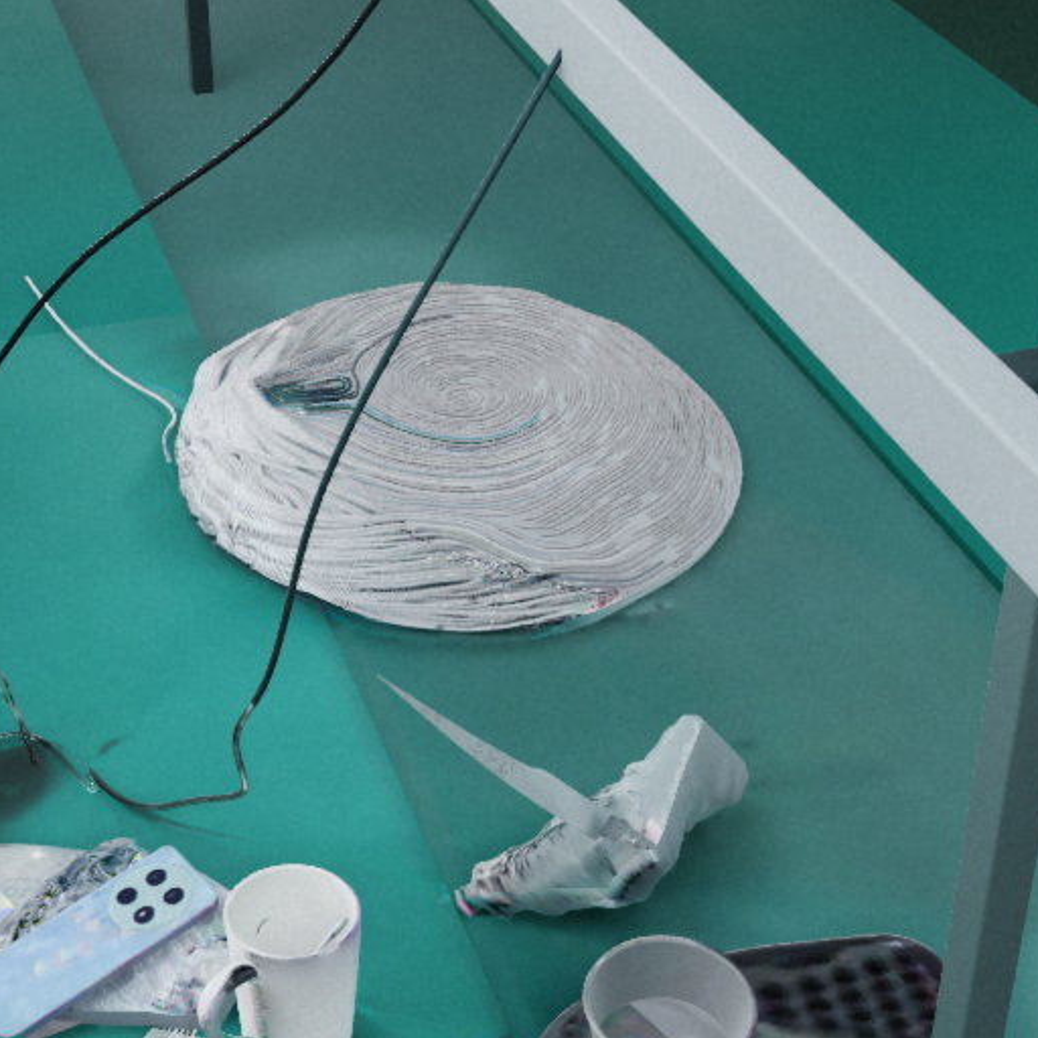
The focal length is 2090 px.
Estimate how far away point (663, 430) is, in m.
1.917
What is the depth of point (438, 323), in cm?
206.0
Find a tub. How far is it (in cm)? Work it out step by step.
Position in the image: (663, 992)
Opposite edges: (587, 1018), (757, 1018)
Size in pixels = 757 - 587 = 170 px
Physical size ≈ 10.5 cm
Distance = focal length × physical size / size in pixels = 2090 × 10.5 / 170 = 129.1 cm
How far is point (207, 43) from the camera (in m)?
2.661
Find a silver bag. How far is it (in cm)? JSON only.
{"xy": [607, 840], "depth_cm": 142.2}
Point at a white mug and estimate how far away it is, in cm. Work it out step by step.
Position in the image: (288, 992)
Opposite edges: (231, 957), (356, 982)
Size in pixels = √((356 - 231)² + (982 - 957)²) = 127 px
Physical size ≈ 8.1 cm
Distance = focal length × physical size / size in pixels = 2090 × 8.1 / 127 = 133.3 cm
